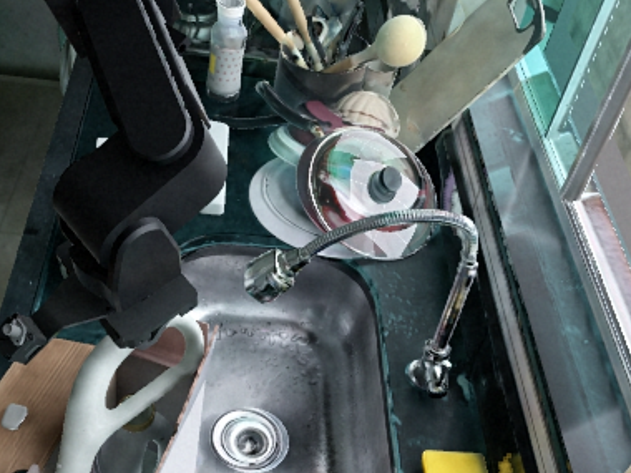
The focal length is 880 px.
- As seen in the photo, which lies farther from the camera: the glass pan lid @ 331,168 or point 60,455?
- That's the glass pan lid @ 331,168.
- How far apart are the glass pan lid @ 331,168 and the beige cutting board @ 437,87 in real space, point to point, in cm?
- It comes to 27 cm.
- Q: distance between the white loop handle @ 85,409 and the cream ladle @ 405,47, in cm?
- Just about 77 cm.
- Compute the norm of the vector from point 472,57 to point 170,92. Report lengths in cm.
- 88 cm
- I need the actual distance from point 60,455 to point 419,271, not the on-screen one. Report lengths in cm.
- About 67 cm.
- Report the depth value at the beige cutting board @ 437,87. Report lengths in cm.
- Depth: 141 cm.
